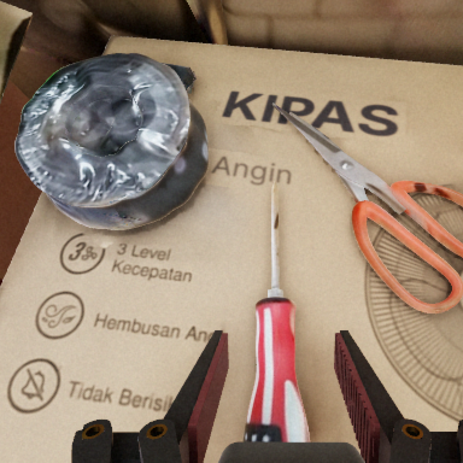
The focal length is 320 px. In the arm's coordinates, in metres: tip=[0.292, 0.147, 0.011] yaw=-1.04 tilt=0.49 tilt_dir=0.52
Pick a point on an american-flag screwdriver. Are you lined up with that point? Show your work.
American-flag screwdriver: at (271, 384)
Going straight down, the gripper lands at: (280, 347)
Gap right in the picture ≈ -0.005 m
Gap up in the picture ≈ -0.021 m
Picture right, in the arm's axes = (cos(yaw), sin(yaw)) = (cos(-1.04), sin(-1.04)) = (0.506, -0.862)
Picture up, in the arm's axes = (-sin(yaw), cos(yaw)) = (0.862, 0.506)
Move = gap right × picture right + gap up × picture up = -0.005 × (0.506, -0.862) + (-0.021) × (0.862, 0.506) = (-0.021, -0.006) m
Target = tip + move = (0.292, 0.147) + (-0.021, -0.006) = (0.271, 0.141) m
Length of the move = √((-0.021)² + (-0.006)²) = 0.022 m
Lined up (within 0.02 m)? 0.022 ≥ 0.02, so no
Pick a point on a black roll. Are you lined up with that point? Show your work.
Black roll: at (97, 145)
Going straight down, the gripper lands at: (280, 347)
Gap right in the picture ≈ -0.139 m
Gap up in the picture ≈ 0.144 m
Picture right, in the arm's axes = (cos(yaw), sin(yaw)) = (cos(-1.04), sin(-1.04)) = (0.506, -0.862)
Picture up, in the arm's axes = (-sin(yaw), cos(yaw)) = (0.862, 0.506)
Move = gap right × picture right + gap up × picture up = -0.139 × (0.506, -0.862) + 0.144 × (0.862, 0.506) = (0.054, 0.193) m
Target = tip + move = (0.292, 0.147) + (0.054, 0.193) = (0.346, 0.340) m
Length of the move = √(0.054² + 0.193²) = 0.200 m
Lined up (within 0.02 m)? 0.200 ≥ 0.02, so no
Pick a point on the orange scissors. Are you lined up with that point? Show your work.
Orange scissors: at (347, 169)
Going straight down, the gripper lands at: (280, 347)
Gap right in the picture ≈ 0.060 m
Gap up in the picture ≈ 0.148 m
Picture right, in the arm's axes = (cos(yaw), sin(yaw)) = (cos(-1.04), sin(-1.04)) = (0.506, -0.862)
Picture up, in the arm's axes = (-sin(yaw), cos(yaw)) = (0.862, 0.506)
Move = gap right × picture right + gap up × picture up = 0.060 × (0.506, -0.862) + 0.148 × (0.862, 0.506) = (0.158, 0.023) m
Target = tip + move = (0.292, 0.147) + (0.158, 0.023) = (0.450, 0.170) m
Length of the move = √(0.158² + 0.023²) = 0.160 m
Lined up (within 0.02 m)? 0.160 ≥ 0.02, so no
